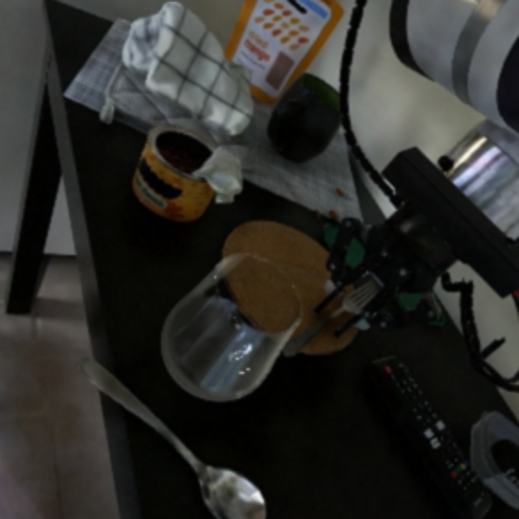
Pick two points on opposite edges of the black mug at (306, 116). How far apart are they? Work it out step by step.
True size ≈ 13.6 cm
Opposite edges: (281, 155), (329, 84)
Size in pixels = √((329 − 281)² + (155 − 84)²) = 86 px
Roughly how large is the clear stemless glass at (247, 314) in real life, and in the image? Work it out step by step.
True size ≈ 11.2 cm
Opposite edges: (178, 384), (286, 275)
Size in pixels = √((286 − 178)² + (384 − 275)²) = 153 px
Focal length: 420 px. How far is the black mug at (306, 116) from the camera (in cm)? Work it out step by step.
Distance = focal length × true size / size in pixels = 420 × 13.6 / 86 = 66.4 cm
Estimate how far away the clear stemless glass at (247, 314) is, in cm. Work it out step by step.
Distance = focal length × true size / size in pixels = 420 × 11.2 / 153 = 30.7 cm
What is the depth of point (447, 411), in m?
0.49
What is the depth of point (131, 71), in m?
0.57
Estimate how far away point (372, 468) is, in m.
0.39
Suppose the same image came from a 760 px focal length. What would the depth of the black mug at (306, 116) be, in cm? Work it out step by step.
Distance = focal length × true size / size in pixels = 760 × 13.6 / 86 = 120.2 cm
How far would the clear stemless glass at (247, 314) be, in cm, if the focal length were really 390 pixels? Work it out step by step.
Distance = focal length × true size / size in pixels = 390 × 11.2 / 153 = 28.5 cm
